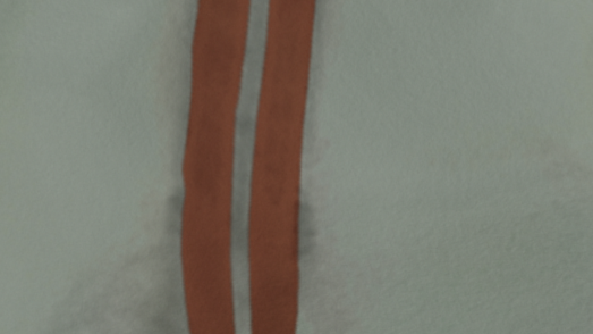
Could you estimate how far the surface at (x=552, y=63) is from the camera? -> Roughly 0.605 metres.
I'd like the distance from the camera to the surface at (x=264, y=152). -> Roughly 0.600 metres from the viewpoint.
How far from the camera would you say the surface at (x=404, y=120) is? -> Its depth is about 0.603 metres.
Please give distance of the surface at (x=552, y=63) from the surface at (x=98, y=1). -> It comes to 0.095 metres.
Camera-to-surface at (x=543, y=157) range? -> 0.602 metres.
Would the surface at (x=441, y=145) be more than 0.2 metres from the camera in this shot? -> Yes
